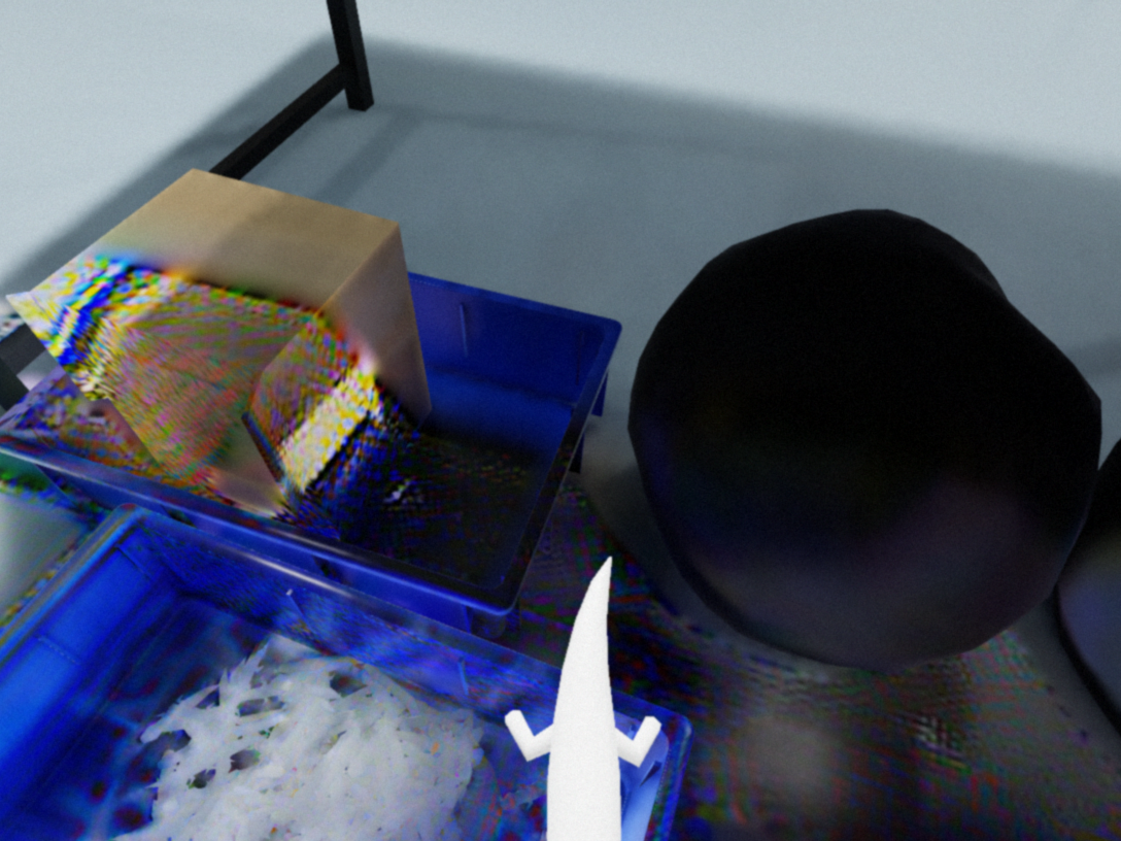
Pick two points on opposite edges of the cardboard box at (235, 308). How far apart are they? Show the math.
Physical size ~ 38.2 cm
Edge pixels: (170, 476), (281, 191)
Size in pixels = sqrt((281 - 170)**2 + (476 - 191)**2) = 306 px
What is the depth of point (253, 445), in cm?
69.7
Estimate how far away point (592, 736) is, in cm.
12.1
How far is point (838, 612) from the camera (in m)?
0.56
